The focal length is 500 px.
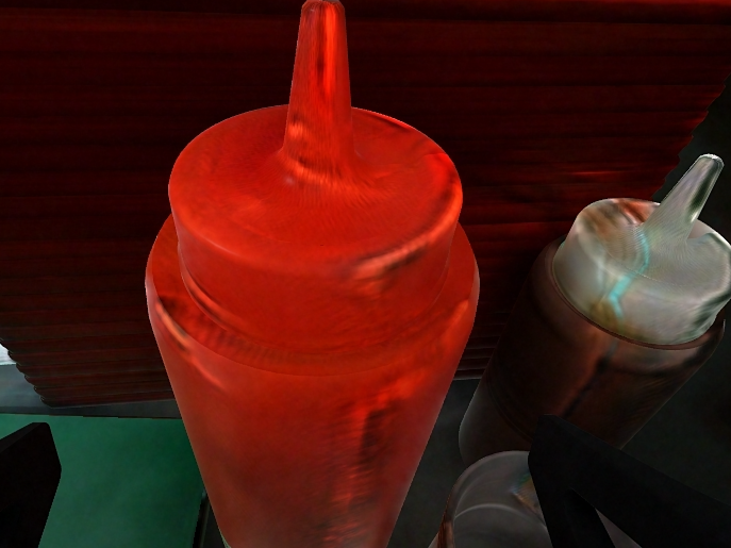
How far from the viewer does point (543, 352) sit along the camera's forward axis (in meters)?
0.20

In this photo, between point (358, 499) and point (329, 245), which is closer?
point (329, 245)

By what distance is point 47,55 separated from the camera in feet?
0.47

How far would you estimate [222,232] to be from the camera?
0.09 metres

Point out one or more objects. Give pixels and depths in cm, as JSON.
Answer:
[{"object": "brown sauce bottle", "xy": [624, 297], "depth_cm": 16.9}]

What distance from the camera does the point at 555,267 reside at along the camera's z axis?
0.19 metres

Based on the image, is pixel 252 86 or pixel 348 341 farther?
pixel 252 86

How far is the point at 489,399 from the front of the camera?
0.24 metres

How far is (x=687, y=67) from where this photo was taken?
0.18 metres

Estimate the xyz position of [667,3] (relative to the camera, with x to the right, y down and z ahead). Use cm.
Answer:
(9.4, -8.4, 16.4)

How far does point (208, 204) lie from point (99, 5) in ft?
0.31

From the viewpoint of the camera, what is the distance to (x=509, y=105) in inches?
7.17

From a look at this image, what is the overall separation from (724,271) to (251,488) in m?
0.16

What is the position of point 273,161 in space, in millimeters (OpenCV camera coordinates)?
(-18, -22, 100)

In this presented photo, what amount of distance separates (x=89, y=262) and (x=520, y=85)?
0.18 meters

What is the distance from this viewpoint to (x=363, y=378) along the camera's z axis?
0.09m

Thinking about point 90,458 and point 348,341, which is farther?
point 90,458

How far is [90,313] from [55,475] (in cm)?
14.2
